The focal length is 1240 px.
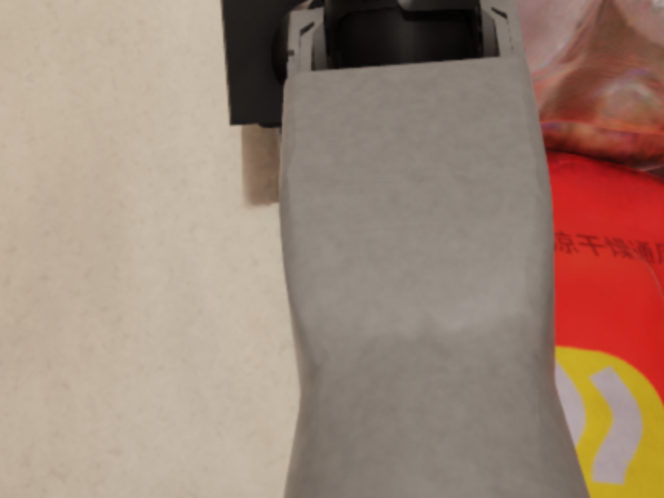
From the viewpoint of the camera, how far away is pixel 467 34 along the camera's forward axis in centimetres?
49.6

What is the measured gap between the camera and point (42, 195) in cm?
71.6

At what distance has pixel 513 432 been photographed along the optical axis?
374 millimetres

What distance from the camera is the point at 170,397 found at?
68.5cm

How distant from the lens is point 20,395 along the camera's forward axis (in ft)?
2.259

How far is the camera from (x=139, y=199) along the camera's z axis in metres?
0.714

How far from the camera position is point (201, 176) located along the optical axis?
0.716m

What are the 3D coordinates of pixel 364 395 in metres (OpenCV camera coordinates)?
(0.010, 0.044, 0.383)

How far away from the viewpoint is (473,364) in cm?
38.5

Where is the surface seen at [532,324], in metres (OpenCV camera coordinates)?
(0.062, 0.023, 0.394)

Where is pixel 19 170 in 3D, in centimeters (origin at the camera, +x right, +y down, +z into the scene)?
(-18.4, -4.6, 72.0)

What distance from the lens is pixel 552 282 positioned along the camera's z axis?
40.3cm
